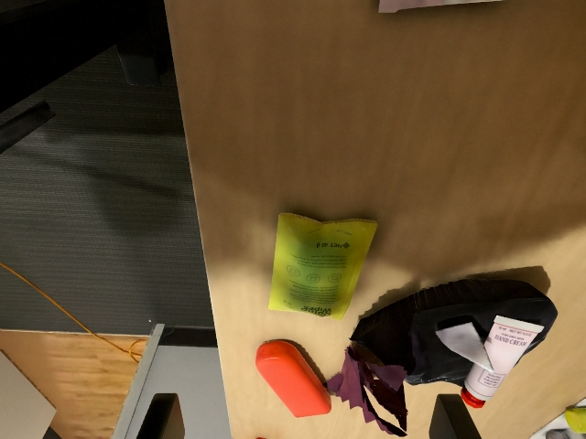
Along the camera's viewing axis, the black pouch at pixel (454, 341) is 23 cm out.
The distance from the camera to the purple cloth at pixel (356, 396) exceeds that to point (535, 9) by 15 cm.
Of the red-orange case at pixel (289, 372) and the pale pink tube at pixel (497, 342), nearest the camera position is the pale pink tube.
